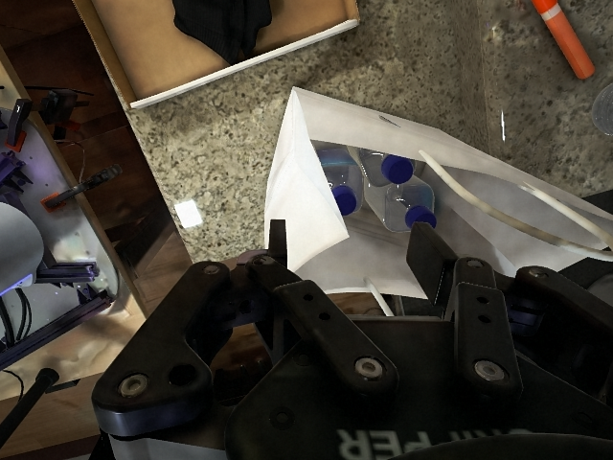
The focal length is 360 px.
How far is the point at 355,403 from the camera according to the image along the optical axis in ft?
0.236

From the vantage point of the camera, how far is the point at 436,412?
74 mm

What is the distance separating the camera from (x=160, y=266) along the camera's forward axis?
5.051 ft

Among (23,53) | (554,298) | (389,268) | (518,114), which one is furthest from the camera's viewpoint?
(23,53)

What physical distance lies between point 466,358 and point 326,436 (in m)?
0.035

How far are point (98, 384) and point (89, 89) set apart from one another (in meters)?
1.503

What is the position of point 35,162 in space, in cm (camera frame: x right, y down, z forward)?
(-46.8, -11.6, 59.0)

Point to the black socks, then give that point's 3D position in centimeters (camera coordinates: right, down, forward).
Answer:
(259, 9), at (-6.0, -27.4, 44.0)

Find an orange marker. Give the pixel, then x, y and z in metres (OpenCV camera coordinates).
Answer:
(572, 41), at (0.279, -0.199, 0.391)

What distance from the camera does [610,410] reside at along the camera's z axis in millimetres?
77

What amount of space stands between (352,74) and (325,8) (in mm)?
91

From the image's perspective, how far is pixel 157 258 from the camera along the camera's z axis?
1523 mm

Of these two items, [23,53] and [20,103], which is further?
[23,53]

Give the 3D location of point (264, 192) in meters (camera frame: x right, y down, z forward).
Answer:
(-0.068, -0.060, 0.565)

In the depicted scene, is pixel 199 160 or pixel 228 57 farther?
pixel 199 160

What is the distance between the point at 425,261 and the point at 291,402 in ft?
0.317

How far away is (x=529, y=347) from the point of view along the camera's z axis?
0.404 ft

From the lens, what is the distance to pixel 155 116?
20.11 inches

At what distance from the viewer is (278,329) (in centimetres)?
10.5
